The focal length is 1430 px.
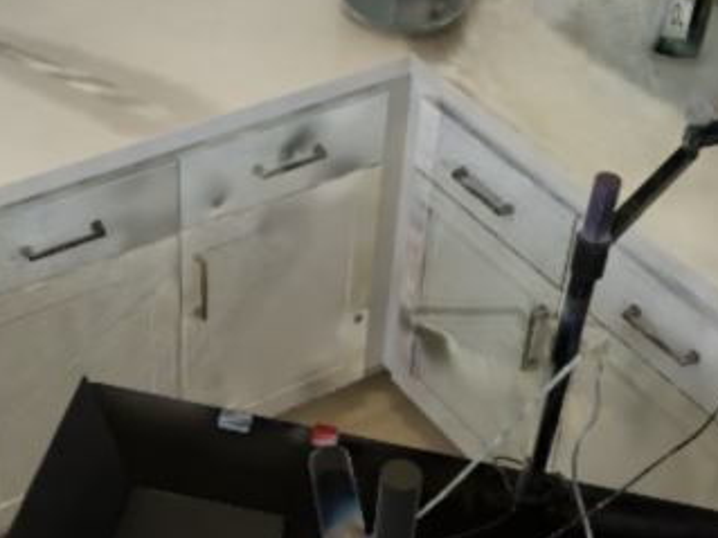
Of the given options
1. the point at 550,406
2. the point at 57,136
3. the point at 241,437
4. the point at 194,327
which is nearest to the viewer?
the point at 550,406

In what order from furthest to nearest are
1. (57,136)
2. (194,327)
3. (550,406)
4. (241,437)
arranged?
(194,327) → (57,136) → (241,437) → (550,406)

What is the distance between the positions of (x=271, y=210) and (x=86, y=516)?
969 millimetres

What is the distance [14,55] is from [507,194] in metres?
0.928

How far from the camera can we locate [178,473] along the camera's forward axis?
204.1cm

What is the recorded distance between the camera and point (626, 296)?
2400mm

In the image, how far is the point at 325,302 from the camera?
295.9 cm

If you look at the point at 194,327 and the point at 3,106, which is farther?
the point at 194,327

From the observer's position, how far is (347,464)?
6.593 ft

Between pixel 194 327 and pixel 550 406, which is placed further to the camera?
pixel 194 327

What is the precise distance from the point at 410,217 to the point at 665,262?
726mm

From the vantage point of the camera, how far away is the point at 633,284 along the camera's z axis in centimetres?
237.6

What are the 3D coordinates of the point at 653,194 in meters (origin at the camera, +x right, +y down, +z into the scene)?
(0.374, -0.095, 1.851)

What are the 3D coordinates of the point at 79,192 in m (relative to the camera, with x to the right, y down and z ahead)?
(-0.472, -0.129, 2.401)

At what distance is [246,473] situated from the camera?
6.725 ft

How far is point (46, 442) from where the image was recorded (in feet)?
8.885

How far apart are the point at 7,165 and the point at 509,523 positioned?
988 millimetres

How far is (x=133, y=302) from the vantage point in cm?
263.2

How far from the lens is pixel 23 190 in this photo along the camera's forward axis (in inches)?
90.70

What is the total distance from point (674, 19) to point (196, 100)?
2.898ft

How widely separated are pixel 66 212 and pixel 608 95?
38.62 inches

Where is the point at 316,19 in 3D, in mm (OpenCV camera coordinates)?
(-82, -478, 2740)
